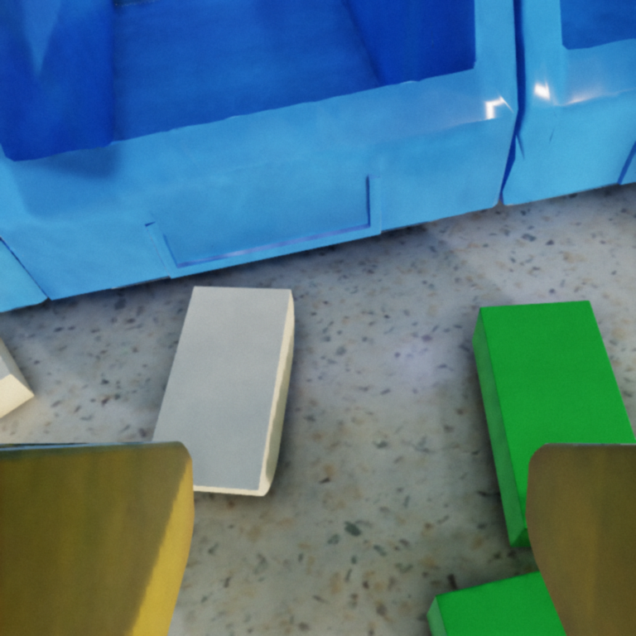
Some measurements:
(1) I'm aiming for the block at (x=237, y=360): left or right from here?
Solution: Compared with the jaws, the block at (x=237, y=360) is off to the left.
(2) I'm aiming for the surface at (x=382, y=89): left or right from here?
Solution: Compared with the jaws, the surface at (x=382, y=89) is off to the right.
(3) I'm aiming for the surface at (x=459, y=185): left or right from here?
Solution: Compared with the jaws, the surface at (x=459, y=185) is off to the right.
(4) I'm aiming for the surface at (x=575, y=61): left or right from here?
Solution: Compared with the jaws, the surface at (x=575, y=61) is off to the right.
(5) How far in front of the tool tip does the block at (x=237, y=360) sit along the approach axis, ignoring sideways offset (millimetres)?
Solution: The block at (x=237, y=360) lies ahead of the gripper tips, along the gripper axis, by 87mm.
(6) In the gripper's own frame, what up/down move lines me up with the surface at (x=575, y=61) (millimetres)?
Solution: The TCP, moving up or down in the gripper frame to center on the surface at (x=575, y=61), needs to go 84mm up.
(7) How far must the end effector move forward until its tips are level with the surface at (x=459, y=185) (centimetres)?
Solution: Along where the gripper points, the separation between its tips and the surface at (x=459, y=185) is 10.9cm.
